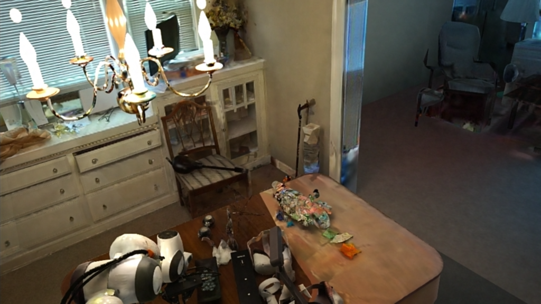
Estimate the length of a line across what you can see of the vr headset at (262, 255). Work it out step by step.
Real span: about 19.2 cm
Endpoints: (258, 235), (267, 274)
Span in pixels = sqrt((267 - 258)^2 + (274 - 235)^2) = 40 px
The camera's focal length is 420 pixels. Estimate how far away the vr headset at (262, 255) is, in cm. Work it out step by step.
Distance = focal length * real span / span in pixels = 420 * 19.2 / 40 = 201.6 cm
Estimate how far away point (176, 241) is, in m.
1.449
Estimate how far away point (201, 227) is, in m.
2.212
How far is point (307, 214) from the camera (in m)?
2.122
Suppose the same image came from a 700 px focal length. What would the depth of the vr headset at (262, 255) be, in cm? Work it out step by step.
Distance = focal length * real span / span in pixels = 700 * 19.2 / 40 = 336.0 cm
